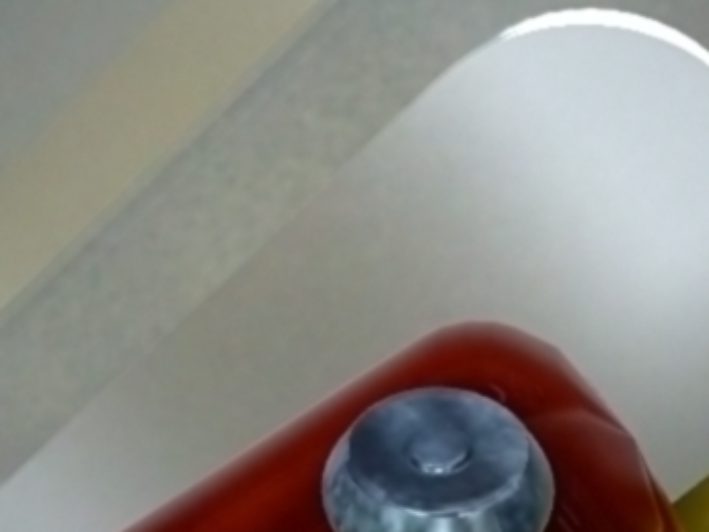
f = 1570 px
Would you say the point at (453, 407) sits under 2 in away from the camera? No.
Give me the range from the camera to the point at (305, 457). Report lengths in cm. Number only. 9.7
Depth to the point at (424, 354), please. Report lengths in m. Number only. 0.097
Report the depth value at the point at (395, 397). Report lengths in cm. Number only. 7.6
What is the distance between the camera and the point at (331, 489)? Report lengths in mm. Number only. 73
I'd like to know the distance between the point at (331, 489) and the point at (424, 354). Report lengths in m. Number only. 0.025
